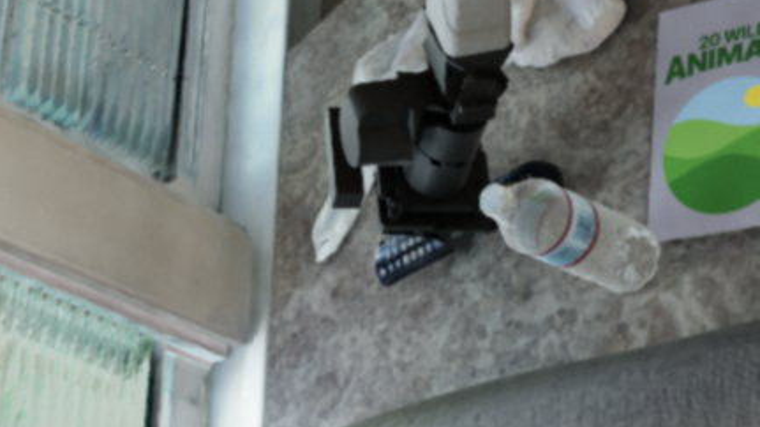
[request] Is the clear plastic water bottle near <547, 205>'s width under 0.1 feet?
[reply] no
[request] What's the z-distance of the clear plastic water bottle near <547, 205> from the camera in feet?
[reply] 4.9 feet
